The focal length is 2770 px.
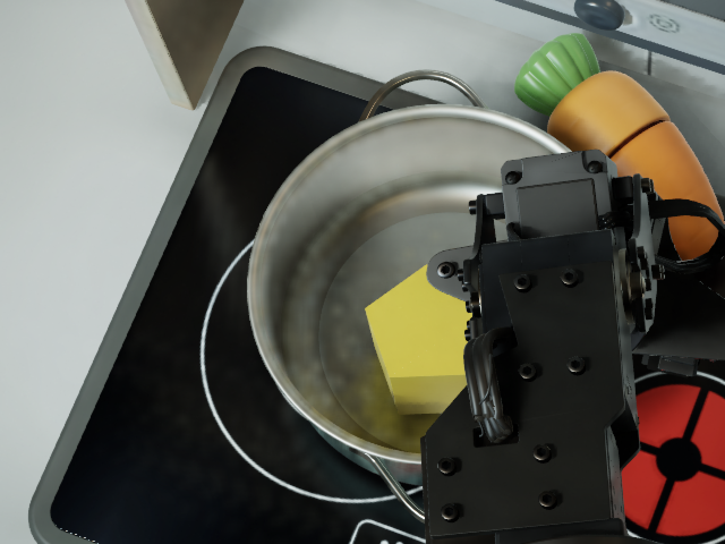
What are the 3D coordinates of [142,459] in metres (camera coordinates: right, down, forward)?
(-0.073, 0.062, 0.920)

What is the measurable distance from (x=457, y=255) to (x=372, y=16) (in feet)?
0.591

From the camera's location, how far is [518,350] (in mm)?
680

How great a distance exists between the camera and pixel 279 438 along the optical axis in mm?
918

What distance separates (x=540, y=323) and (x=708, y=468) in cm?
23.6

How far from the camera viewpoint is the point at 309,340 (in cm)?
92.7

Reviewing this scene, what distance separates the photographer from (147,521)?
91.2 cm

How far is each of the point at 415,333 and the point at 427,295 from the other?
0.014 meters

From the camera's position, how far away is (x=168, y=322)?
936 millimetres

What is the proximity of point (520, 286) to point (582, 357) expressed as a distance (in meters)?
0.024

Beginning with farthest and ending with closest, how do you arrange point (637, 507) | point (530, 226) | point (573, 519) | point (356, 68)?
point (356, 68) → point (637, 507) → point (530, 226) → point (573, 519)

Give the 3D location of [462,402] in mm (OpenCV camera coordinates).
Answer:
(25, 32, 678)

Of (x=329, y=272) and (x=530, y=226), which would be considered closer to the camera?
(x=530, y=226)

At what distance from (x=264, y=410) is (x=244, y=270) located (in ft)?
0.167

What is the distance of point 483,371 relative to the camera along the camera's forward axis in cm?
67.0

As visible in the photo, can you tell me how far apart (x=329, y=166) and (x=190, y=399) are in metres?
0.093

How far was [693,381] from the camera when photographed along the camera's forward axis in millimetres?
912

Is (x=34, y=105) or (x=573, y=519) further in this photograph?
(x=34, y=105)

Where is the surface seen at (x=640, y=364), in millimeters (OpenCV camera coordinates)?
(92, 31, 916)

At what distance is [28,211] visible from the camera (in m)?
0.958

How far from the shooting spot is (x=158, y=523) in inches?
35.89

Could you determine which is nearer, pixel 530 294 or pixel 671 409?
pixel 530 294

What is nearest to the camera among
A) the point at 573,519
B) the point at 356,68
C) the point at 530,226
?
the point at 573,519
